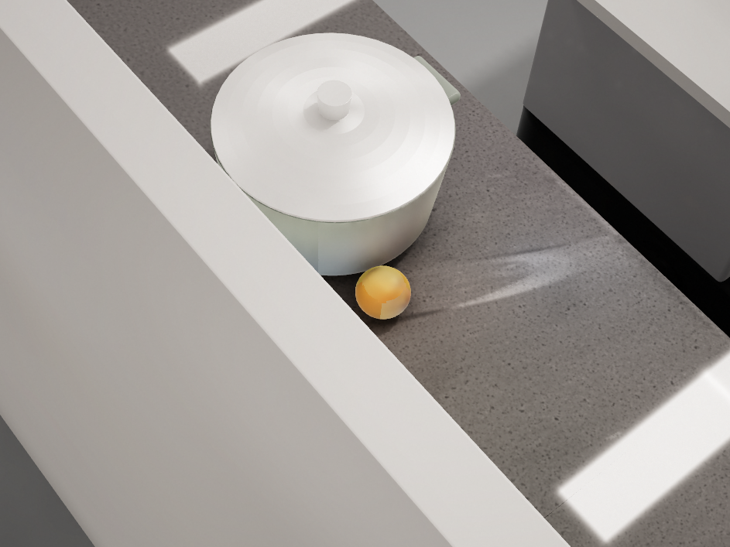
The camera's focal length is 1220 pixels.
From the lens, the white lidded pot at <368, 112> is about 4.2 ft away.
Of the surface at <125, 37> and the surface at <246, 193>, the camera is farther from the surface at <125, 37>.
Seen from the camera, the surface at <636, 237> lies at a depth of 7.2 ft.
A straight line from the white lidded pot at <368, 112> to the orange at <382, 301> would be 0.7 ft long.
The orange at <382, 301> is at a depth of 4.2 ft.
Taking depth into account, the surface at <632, 307> and the surface at <432, 319> are 0.7 ft apart.
From the viewpoint of this photo, the surface at <432, 319> is 4.4 ft away.
Measured from the camera, the closer of the surface at <716, 217> and the surface at <632, 307> is the surface at <632, 307>.
